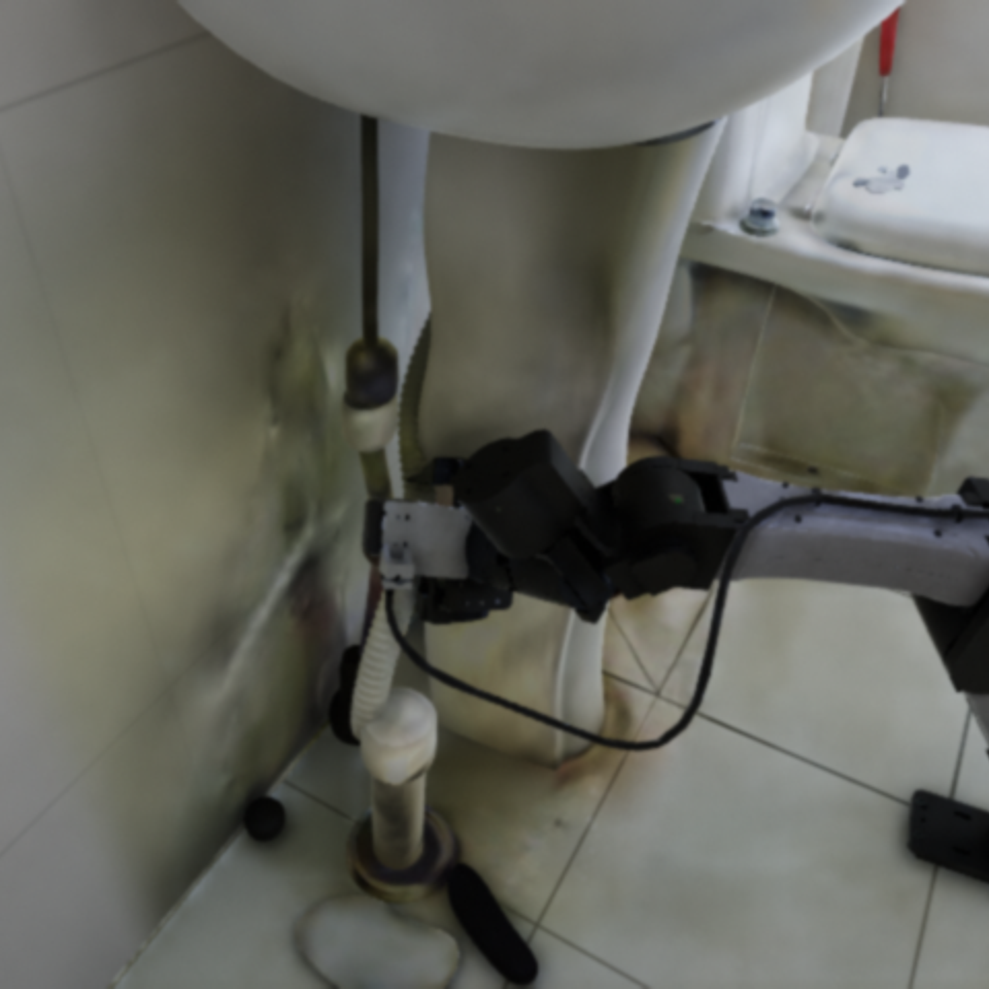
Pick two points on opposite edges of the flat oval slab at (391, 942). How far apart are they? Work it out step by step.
Real size ≈ 14.1 cm
Edge pixels: (297, 942), (454, 942)
Apparent size = 454 - 297 = 157 px
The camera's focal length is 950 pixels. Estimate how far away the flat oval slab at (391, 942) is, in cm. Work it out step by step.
Distance = focal length * real size / apparent size = 950 * 14.1 / 157 = 85.3 cm
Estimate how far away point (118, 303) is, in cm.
57.8
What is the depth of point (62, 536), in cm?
60.2
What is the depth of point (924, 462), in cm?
120.4
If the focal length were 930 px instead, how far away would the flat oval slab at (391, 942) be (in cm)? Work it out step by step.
Distance = focal length * real size / apparent size = 930 * 14.1 / 157 = 83.5 cm
